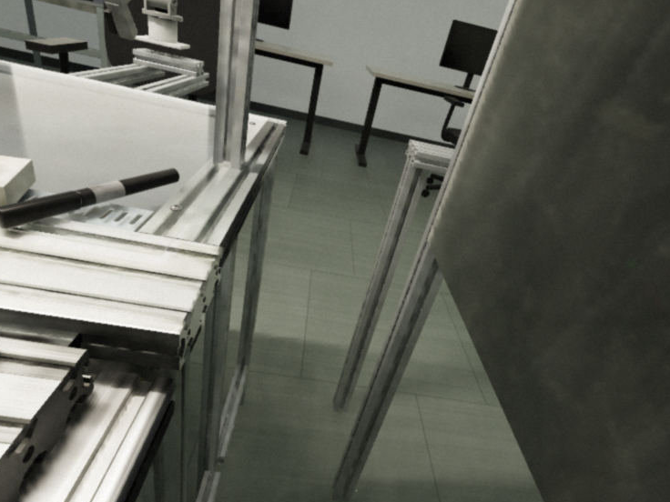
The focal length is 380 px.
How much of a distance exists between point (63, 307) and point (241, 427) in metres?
0.883

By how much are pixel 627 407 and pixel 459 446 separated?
3.284 ft

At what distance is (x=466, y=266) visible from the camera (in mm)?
390

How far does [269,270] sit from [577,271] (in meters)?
1.421

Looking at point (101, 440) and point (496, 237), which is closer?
point (101, 440)

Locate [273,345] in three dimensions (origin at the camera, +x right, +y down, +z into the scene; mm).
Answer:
(-201, 308, 1234)

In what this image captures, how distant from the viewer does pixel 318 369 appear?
1.184m

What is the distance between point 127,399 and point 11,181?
0.176m

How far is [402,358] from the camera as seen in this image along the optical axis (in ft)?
2.101

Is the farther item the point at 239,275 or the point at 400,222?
the point at 239,275

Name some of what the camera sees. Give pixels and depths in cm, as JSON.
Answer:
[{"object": "black marker", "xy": [15, 212], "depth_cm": 23.5}]

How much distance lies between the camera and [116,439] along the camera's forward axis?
18.6 centimetres

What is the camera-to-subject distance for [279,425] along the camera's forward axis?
0.997 m

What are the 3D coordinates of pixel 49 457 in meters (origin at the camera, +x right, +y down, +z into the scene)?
(-0.128, 0.093, 0.170)

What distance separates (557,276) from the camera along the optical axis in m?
0.254

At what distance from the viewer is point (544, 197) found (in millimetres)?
282

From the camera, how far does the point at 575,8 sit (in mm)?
284

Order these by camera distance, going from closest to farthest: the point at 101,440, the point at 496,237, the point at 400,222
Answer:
the point at 101,440
the point at 496,237
the point at 400,222
